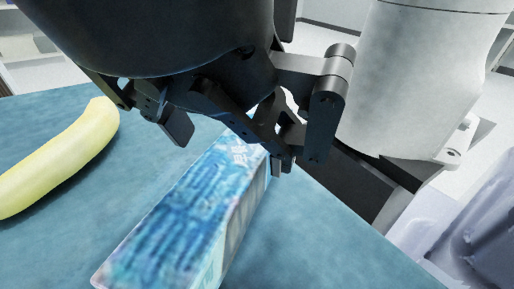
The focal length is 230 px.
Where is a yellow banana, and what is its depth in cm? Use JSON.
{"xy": [14, 185], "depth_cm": 17.9}
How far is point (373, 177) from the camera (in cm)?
25.0
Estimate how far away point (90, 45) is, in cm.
5.4
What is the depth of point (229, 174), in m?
0.17
